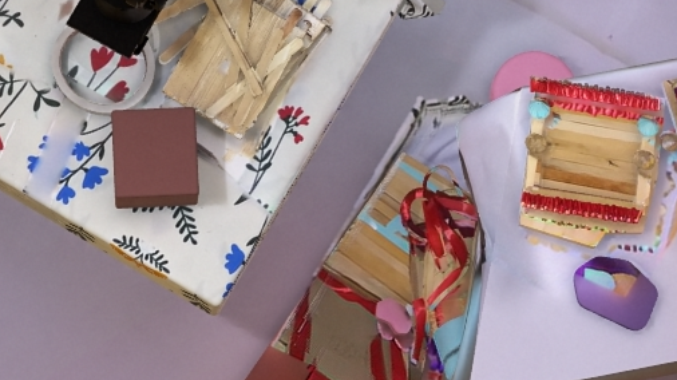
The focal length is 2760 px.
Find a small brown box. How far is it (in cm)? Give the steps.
Position in the image: (165, 177)
Edge pixels: (113, 159), (197, 155)
Apparent size = √((197 - 113)² + (159 - 155)²) = 84 px
Real size ≈ 7.8 cm
Distance = focal length × real size / apparent size = 2760 × 7.8 / 84 = 256.3 cm
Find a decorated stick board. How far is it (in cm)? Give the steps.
Position in the image: (613, 135)
Edge pixels: (584, 245), (609, 87)
Apparent size = √((609 - 584)² + (245 - 87)²) = 160 px
Real size ≈ 15.1 cm
Distance = focal length × real size / apparent size = 2760 × 15.1 / 160 = 260.5 cm
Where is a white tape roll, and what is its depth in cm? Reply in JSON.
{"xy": [60, 42], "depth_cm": 262.2}
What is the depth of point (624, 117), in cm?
259.2
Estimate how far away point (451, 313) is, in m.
2.737
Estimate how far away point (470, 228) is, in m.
2.789
